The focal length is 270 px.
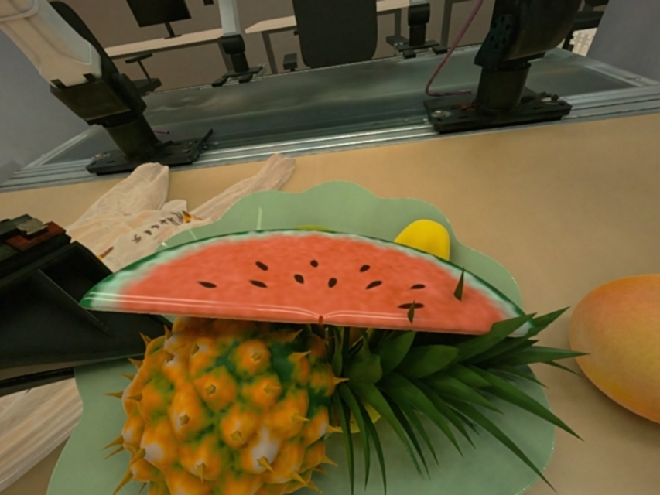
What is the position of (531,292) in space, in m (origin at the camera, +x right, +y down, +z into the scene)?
(0.163, 0.036, 0.212)

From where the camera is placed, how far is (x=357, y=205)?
0.221 meters

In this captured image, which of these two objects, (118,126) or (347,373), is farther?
(118,126)

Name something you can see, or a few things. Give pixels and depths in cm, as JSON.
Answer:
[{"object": "watermelon slice", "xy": [237, 287], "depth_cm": 9.9}, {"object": "pineapple", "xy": [184, 415], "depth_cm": 8.7}]

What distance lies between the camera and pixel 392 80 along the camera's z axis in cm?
65.3

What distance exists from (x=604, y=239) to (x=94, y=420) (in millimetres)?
386

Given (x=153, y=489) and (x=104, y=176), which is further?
(x=104, y=176)

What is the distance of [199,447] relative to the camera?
0.287 ft

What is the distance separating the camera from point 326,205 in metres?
0.228

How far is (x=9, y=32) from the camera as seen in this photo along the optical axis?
1.029ft

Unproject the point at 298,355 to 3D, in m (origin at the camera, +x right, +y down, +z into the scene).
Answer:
(-0.011, 0.041, 0.103)

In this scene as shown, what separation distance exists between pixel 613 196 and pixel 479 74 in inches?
18.33

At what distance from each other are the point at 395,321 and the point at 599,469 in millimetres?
155

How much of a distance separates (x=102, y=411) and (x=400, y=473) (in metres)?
0.146

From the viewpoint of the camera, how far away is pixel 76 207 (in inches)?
17.19

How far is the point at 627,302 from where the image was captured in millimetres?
131

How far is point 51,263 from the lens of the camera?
14.2 centimetres

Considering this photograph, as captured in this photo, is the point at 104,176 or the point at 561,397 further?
the point at 104,176
